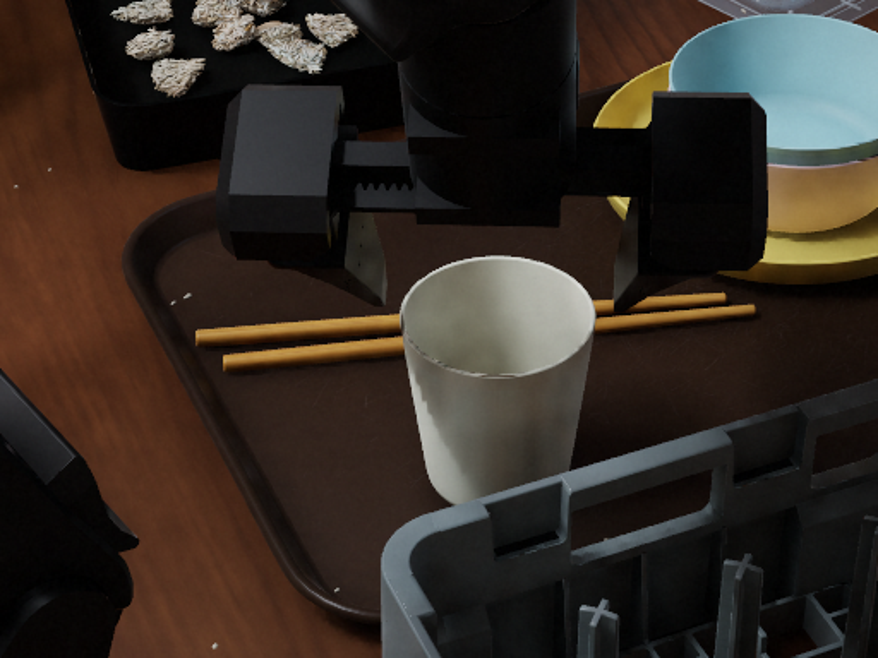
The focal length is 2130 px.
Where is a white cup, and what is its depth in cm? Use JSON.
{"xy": [463, 331], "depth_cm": 86.5}
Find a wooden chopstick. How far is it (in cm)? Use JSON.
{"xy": [324, 331], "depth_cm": 94.3}
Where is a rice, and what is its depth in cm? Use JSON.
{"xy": [263, 35], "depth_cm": 113.6}
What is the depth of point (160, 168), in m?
1.063
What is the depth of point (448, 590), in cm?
73.2
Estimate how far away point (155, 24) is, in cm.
116.9
